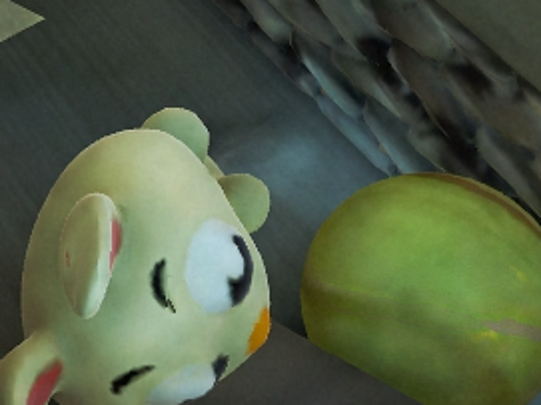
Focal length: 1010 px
> Estimate depth: the pale yellow toy animal at (138, 262). [centimeters]
19.2
> Does the camera see the yellow tennis ball at (436, 292) from a shorter distance than point (112, 350)? (Y/N)
N
> How far from point (96, 286) is the yellow tennis ball at (436, 292), in centimeters?
10.5
